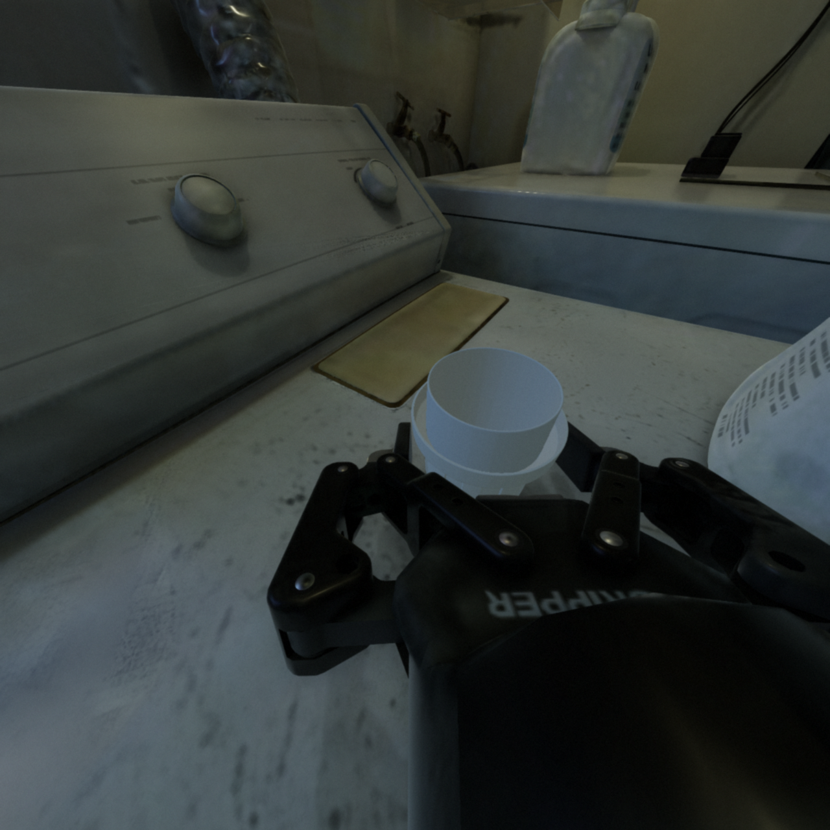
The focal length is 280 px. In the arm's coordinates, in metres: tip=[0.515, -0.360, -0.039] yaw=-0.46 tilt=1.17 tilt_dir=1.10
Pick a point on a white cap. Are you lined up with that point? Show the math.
White cap: pixel (486, 422)
Where the gripper would land, going straight down: (474, 442)
Error right in the picture ≈ 0.007 m
Error up in the picture ≈ 0.008 m
Picture right, in the arm's axes = (cos(yaw), sin(yaw)) = (cos(-0.46), sin(-0.46)) = (0.896, -0.444)
Picture up, in the arm's axes = (-sin(yaw), cos(yaw)) = (0.444, 0.896)
Move = error right × picture right + error up × picture up = 0.007 × (0.896, -0.444) + 0.008 × (0.444, 0.896) = (0.010, 0.004) m
Goal = tip + move = (0.515, -0.360) + (0.010, 0.004) = (0.525, -0.356) m
Length of the move = √(0.010² + 0.004²) = 0.011 m
Lined up (within 0.02 m)? 0.011 < 0.02, so yes
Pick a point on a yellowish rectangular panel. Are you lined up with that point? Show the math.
Yellowish rectangular panel: pixel (393, 351)
Where the gripper would land, going straight down: (474, 442)
Error right in the picture ≈ -0.058 m
Error up in the picture ≈ 0.105 m
Picture right, in the arm's axes = (cos(yaw), sin(yaw)) = (cos(-0.46), sin(-0.46)) = (0.896, -0.444)
Picture up, in the arm's axes = (-sin(yaw), cos(yaw)) = (0.444, 0.896)
Move = error right × picture right + error up × picture up = -0.058 × (0.896, -0.444) + 0.105 × (0.444, 0.896) = (-0.005, 0.120) m
Goal = tip + move = (0.515, -0.360) + (-0.005, 0.120) = (0.510, -0.240) m
Length of the move = √((-0.005)² + 0.120²) = 0.120 m
Lined up (within 0.02 m)? 0.120 ≥ 0.02, so no
